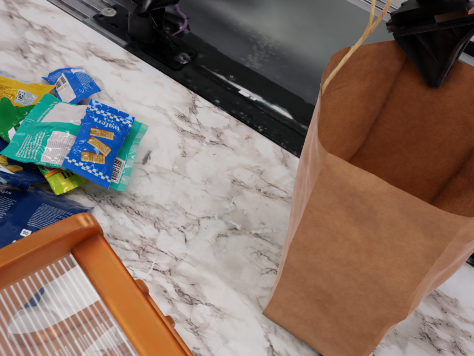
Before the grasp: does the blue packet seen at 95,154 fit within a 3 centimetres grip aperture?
No

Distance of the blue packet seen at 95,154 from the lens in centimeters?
63.8

